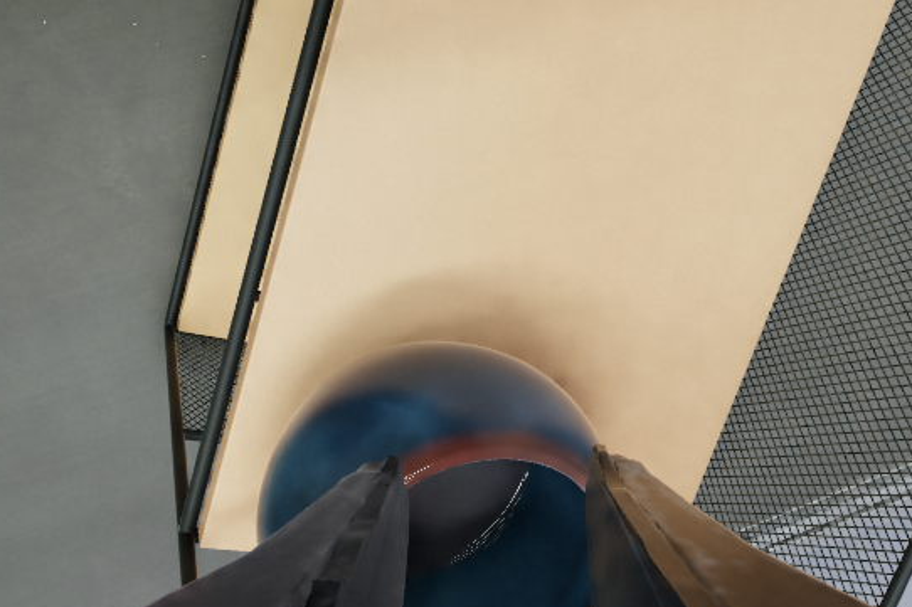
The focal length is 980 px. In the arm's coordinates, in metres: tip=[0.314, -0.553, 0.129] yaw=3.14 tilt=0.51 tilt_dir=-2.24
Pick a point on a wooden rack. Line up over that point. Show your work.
Wooden rack: at (680, 152)
Spot straight below the gripper: (303, 159)
Error right in the image ≈ 0.104 m
Error up in the image ≈ -0.006 m
Image right, in the arm's axes = (cos(yaw), sin(yaw)) = (cos(3.14), sin(3.14)) = (-1.000, 0.002)
Image up, in the arm's axes = (-sin(yaw), cos(yaw)) = (-0.002, -1.000)
Move = error right * image right + error up * image up = 0.104 * (-1.000, 0.002) + (-0.006) * (-0.002, -1.000) = (-0.104, 0.006) m
Target = tip + move = (0.314, -0.553) + (-0.104, 0.006) = (0.210, -0.547) m
Distance to move = sqrt((-0.104)^2 + 0.006^2) = 0.104 m
Lined up before moving (within 0.02 m)? 0.104 >= 0.02, so no
